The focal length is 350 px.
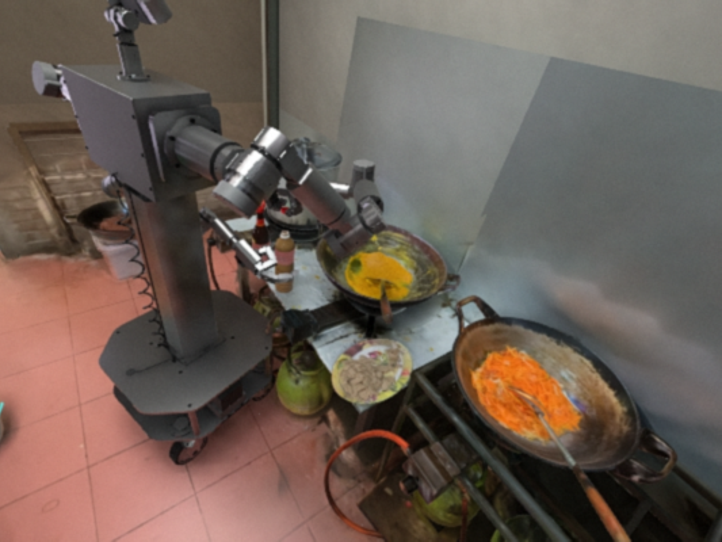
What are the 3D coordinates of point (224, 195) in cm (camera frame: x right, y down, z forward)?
(-25.2, -13.7, 63.4)

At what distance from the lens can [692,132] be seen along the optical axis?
2.610ft

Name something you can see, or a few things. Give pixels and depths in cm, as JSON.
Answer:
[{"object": "wok", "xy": [618, 422], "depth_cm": 86.9}]

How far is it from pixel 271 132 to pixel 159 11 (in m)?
0.363

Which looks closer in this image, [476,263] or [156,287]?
[156,287]

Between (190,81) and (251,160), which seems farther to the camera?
(190,81)

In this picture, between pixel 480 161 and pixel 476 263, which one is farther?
pixel 476 263

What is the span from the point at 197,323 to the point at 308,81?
1576mm

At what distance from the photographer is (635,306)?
3.108ft

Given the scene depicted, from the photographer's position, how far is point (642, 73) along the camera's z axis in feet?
2.868

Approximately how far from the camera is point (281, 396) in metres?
1.509

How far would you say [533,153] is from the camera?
107.9 centimetres

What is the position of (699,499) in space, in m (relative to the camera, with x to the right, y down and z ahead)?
(0.880, 0.595, 0.921)

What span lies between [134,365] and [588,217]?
1.532 metres

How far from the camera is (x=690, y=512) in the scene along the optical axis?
94.3 centimetres

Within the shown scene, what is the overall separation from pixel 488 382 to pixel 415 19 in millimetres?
1349

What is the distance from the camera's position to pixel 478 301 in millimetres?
1069

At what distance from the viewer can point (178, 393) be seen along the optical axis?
115.2cm
